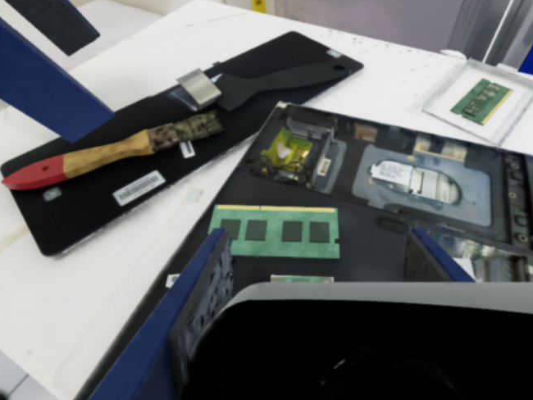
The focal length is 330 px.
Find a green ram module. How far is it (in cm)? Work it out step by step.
Position in the image: (263, 235)
Edge pixels: (209, 229), (338, 233)
Apparent size = √((338 − 209)² + (233 − 229)²) = 129 px
True size ≈ 6.5 cm
Distance from the camera = focal length × true size ÷ apparent size = 330 × 6.5 ÷ 129 = 16.6 cm
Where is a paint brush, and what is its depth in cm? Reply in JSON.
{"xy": [149, 138], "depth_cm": 24.4}
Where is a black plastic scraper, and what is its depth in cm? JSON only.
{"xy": [239, 97], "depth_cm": 28.1}
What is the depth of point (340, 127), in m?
0.234
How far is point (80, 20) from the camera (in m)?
0.213
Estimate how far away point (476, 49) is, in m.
0.355
